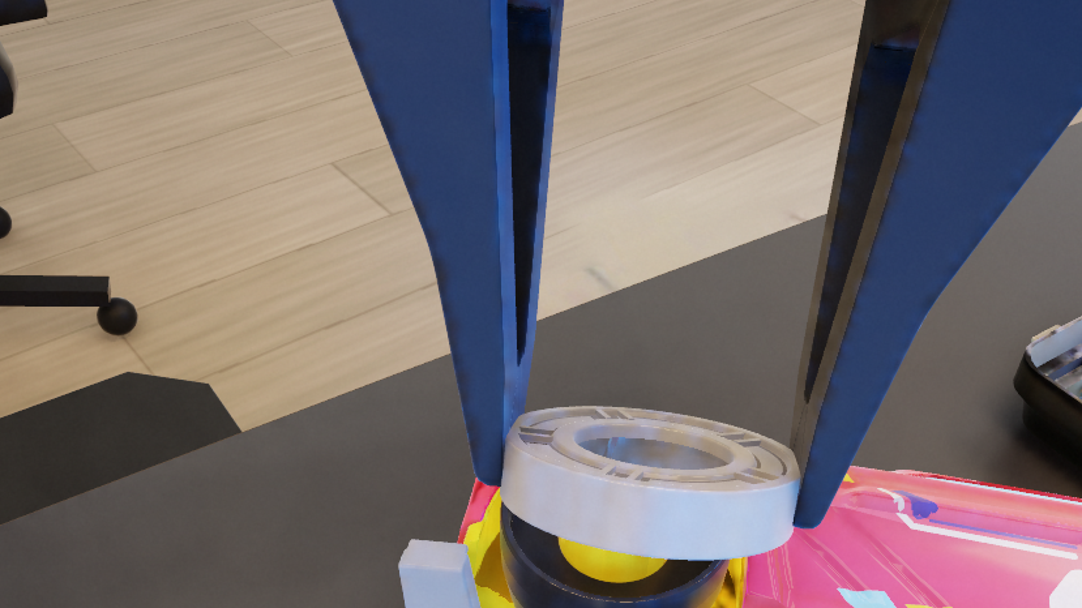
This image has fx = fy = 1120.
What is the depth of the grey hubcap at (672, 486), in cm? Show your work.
True size ≈ 3.6 cm
Endpoints: (504, 462), (796, 504)
Size in the image = √((796 - 504)² + (504 - 462)²) = 295 px
Distance from the camera = focal length · true size / size in the image = 1120 · 3.6 / 295 = 13.7 cm
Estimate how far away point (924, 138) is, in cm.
10.8
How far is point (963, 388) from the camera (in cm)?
39.3
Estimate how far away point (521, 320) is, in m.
0.147
